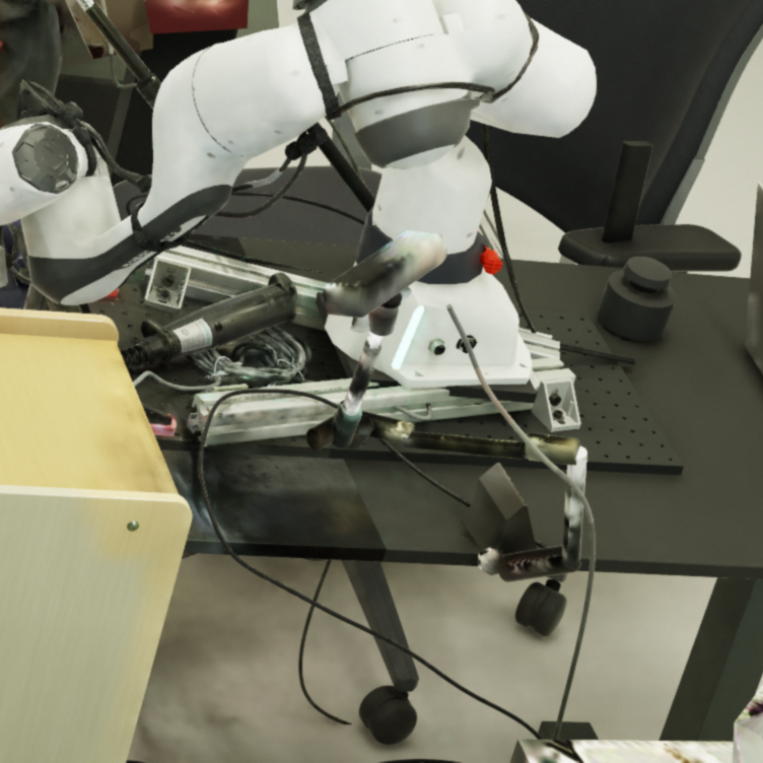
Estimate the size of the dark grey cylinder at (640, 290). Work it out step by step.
Physical span ≈ 9.6 cm
Edges: (625, 337), (652, 258)
Span in pixels = sqrt((652 - 625)^2 + (337 - 258)^2) = 83 px
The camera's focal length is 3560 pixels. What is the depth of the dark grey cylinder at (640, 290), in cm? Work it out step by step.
Distance from the camera = focal length * physical span / span in pixels = 3560 * 9.6 / 83 = 411.8 cm
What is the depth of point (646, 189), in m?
4.411
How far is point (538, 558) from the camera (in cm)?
348.3
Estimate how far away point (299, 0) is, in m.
3.272
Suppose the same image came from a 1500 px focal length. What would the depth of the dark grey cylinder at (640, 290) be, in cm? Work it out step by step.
Distance from the camera = focal length * physical span / span in pixels = 1500 * 9.6 / 83 = 173.5 cm
